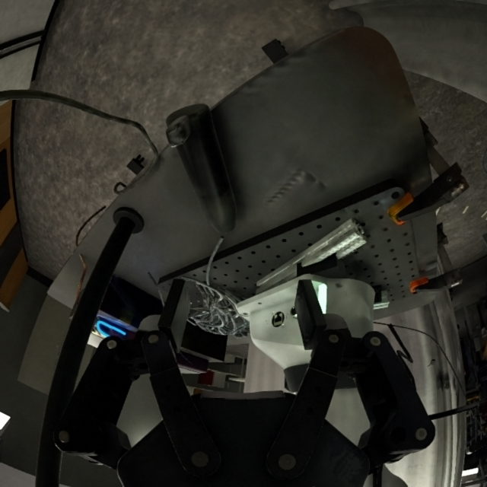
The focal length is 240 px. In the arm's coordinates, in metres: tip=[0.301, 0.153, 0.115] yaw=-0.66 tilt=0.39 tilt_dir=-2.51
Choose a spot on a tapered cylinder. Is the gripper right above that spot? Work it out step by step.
Tapered cylinder: pixel (197, 157)
Going straight down, the gripper lands at: (259, 156)
Gap right in the image ≈ -0.053 m
Gap up in the image ≈ 0.021 m
Image right, in the arm's axes = (cos(yaw), sin(yaw)) = (cos(-0.66), sin(-0.66)) = (0.790, -0.613)
Image up, in the arm's axes = (-sin(yaw), cos(yaw)) = (0.613, 0.790)
Move = gap right × image right + gap up × image up = -0.053 × (0.790, -0.613) + 0.021 × (0.613, 0.790) = (-0.029, 0.049) m
Target = tip + move = (0.301, 0.153) + (-0.029, 0.049) = (0.272, 0.202) m
Distance to move = √((-0.029)² + 0.049²) = 0.057 m
Lined up (within 0.02 m)? 0.057 ≥ 0.02, so no
